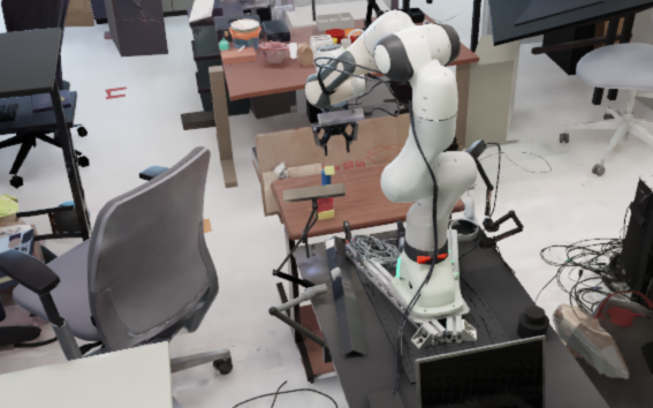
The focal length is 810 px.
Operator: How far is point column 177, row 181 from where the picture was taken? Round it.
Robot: 2.3m
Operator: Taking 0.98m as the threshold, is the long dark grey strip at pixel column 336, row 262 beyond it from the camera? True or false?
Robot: True
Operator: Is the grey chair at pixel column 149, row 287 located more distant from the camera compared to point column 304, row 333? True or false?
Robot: True
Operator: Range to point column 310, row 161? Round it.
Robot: 2.9m
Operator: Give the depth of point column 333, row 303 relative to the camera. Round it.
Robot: 2.3m
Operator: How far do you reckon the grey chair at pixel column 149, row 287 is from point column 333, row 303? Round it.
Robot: 0.6m
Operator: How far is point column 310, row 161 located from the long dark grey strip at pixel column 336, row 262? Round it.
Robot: 0.6m
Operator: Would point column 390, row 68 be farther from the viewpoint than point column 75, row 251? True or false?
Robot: False
